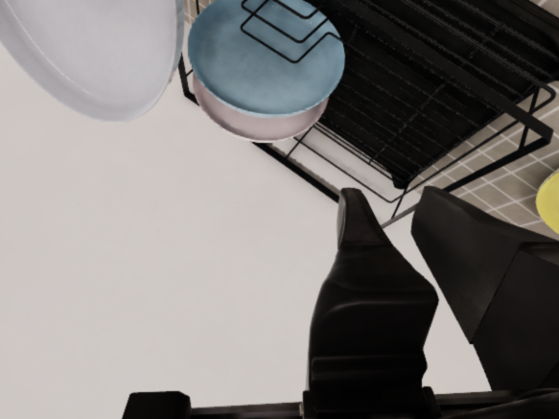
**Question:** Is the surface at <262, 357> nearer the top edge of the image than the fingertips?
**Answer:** No.

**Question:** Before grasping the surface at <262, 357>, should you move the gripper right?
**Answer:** No

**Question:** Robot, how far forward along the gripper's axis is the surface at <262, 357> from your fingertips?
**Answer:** The forward offset of the surface at <262, 357> from the gripper's fingertips along the gripper's axis is 14.6 centimetres.

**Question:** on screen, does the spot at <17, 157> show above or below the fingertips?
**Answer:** The spot at <17, 157> appears above the fingertips in the picture.

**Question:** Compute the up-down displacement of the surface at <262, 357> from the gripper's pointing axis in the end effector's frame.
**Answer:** The tool-frame vertical offset from the gripper line to the surface at <262, 357> comes out to 33.9 centimetres down.

